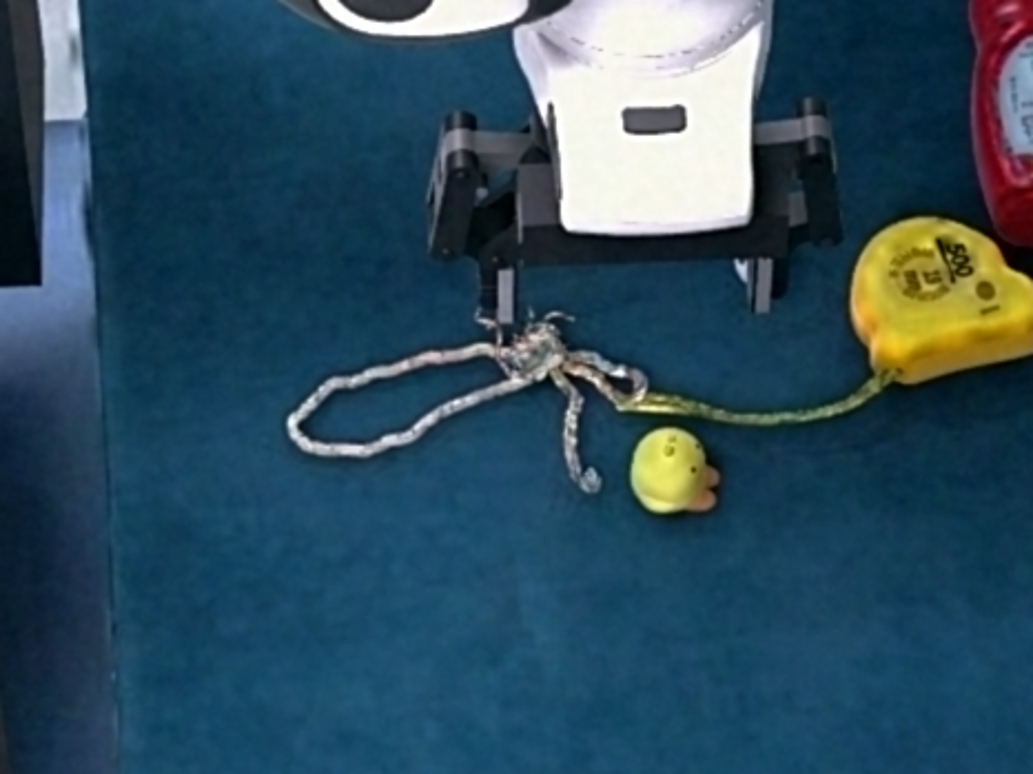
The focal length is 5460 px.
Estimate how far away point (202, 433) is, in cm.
233.2
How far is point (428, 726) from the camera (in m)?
2.251
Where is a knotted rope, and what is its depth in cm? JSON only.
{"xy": [544, 347], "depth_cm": 234.4}
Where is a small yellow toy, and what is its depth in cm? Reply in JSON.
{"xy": [679, 457], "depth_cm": 228.9}
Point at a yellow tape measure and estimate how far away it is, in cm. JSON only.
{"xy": [934, 300], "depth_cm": 232.9}
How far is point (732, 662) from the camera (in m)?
2.269
